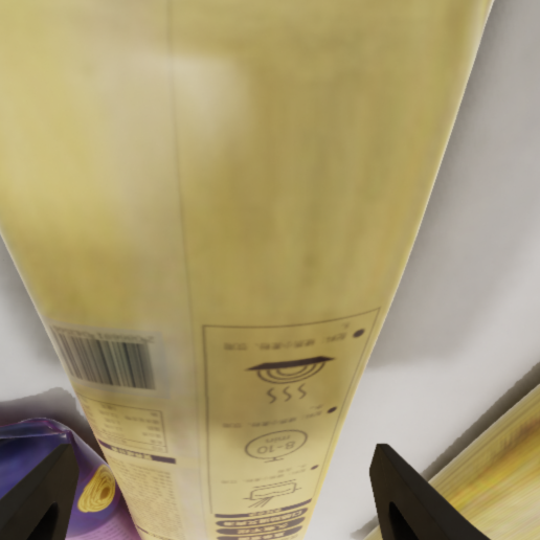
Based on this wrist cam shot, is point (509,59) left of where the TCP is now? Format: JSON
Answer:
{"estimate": false}
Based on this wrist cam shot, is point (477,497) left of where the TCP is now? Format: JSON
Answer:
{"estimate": false}
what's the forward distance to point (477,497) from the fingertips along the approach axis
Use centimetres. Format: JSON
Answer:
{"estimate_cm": 2.1}
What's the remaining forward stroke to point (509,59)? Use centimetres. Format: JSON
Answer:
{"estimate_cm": 0.9}
